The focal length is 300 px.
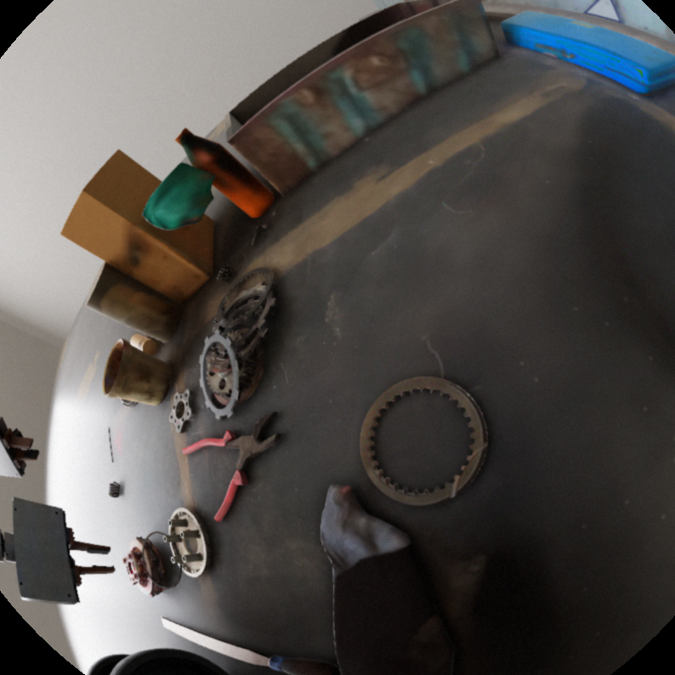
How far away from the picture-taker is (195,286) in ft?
1.779

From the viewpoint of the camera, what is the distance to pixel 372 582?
0.190m

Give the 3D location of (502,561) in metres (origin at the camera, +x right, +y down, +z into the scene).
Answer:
(0.123, 0.173, 0.161)

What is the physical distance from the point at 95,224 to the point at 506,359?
589 mm

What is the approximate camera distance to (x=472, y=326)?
24.5cm

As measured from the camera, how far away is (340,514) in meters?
0.228

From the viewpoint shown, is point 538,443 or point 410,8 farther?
point 410,8

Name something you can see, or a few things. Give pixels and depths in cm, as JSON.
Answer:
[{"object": "dark brown rag", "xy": [372, 557], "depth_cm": 19.9}, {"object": "yellow-tan block", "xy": [149, 250], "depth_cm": 44.1}, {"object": "blue box", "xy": [531, 36], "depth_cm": 27.8}, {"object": "pink handled pliers", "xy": [251, 446], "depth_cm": 32.2}, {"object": "grey-brown cylinder", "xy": [110, 297], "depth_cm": 42.7}, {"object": "toothed clutch plate", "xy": [393, 493], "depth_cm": 22.8}]

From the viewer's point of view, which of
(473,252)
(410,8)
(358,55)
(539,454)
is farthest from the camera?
(410,8)

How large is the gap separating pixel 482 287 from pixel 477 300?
0.014 meters

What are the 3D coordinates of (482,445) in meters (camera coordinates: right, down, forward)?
(0.111, 0.085, 0.204)

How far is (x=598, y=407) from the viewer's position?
0.535 ft

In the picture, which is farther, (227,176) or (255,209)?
(255,209)

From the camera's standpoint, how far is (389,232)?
334 millimetres

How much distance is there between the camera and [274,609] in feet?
0.775

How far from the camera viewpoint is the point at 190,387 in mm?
450

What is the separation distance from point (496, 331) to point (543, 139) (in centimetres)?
27.0

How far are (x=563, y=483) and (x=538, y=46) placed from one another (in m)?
0.721
